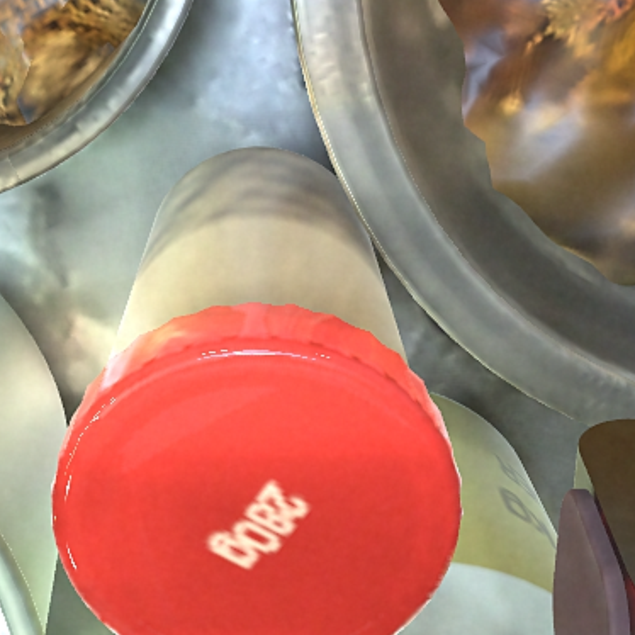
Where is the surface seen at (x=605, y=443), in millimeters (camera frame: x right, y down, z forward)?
(43, 19, 146)

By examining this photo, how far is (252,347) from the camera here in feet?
0.459

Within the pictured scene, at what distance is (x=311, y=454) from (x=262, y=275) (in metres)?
0.038

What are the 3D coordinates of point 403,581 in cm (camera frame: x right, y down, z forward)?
(1.4, 4.3, 15.9)

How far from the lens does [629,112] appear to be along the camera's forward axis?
24.6 centimetres

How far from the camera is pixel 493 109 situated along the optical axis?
24.5 centimetres

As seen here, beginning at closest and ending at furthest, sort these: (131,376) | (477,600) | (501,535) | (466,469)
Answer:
(131,376) → (477,600) → (501,535) → (466,469)

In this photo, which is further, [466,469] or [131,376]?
[466,469]

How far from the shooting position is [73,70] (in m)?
0.208

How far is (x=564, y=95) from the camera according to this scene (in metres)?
0.244

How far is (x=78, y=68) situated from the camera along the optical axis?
8.24 inches

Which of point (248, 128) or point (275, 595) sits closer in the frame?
point (275, 595)

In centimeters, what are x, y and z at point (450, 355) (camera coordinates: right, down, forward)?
(4.0, 1.1, 28.9)

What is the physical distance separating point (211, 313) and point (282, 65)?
0.121 m

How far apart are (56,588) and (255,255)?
0.188 metres

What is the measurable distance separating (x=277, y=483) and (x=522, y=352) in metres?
0.103

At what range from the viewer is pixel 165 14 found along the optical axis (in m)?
0.174

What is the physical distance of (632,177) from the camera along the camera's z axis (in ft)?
0.828

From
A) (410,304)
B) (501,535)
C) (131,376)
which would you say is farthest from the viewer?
(410,304)

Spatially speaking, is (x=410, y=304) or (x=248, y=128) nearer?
(x=248, y=128)

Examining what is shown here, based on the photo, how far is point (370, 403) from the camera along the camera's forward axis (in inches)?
5.68

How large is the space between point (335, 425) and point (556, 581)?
4.2 centimetres

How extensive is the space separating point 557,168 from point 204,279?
116mm
